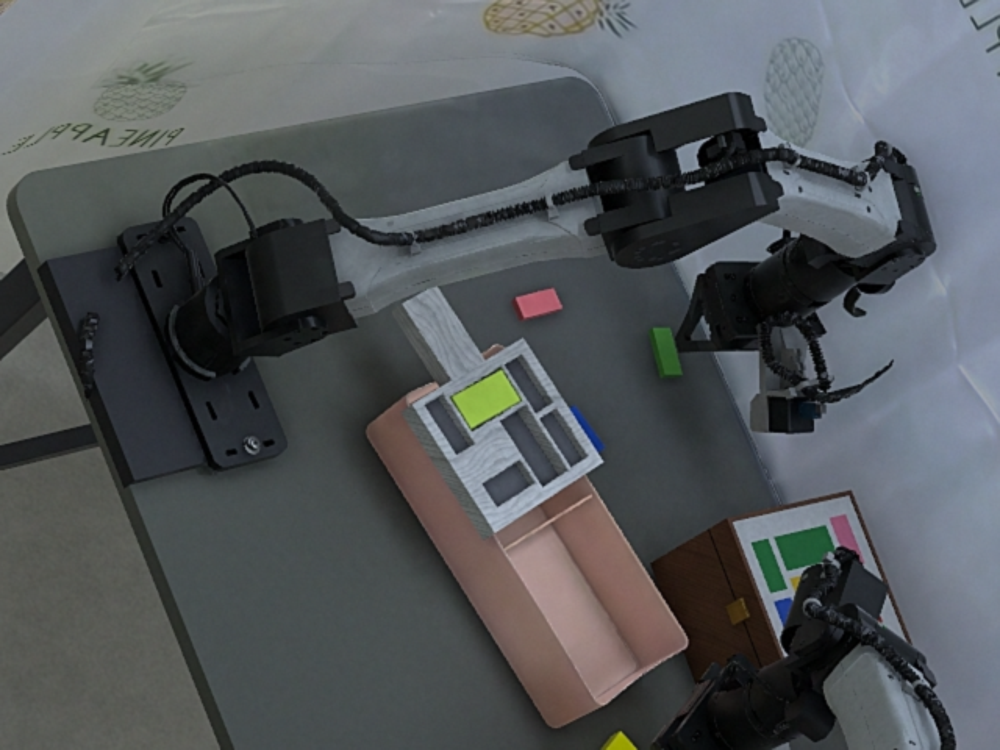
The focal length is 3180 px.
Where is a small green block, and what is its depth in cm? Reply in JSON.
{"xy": [660, 342], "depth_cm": 267.6}
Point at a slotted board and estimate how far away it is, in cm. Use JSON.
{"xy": [491, 486], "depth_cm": 242.5}
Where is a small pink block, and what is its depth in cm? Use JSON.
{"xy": [525, 308], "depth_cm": 260.8}
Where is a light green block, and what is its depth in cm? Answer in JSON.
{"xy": [482, 407], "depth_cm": 244.0}
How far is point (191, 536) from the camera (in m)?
2.351
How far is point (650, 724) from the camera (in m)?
2.521
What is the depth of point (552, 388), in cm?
248.6
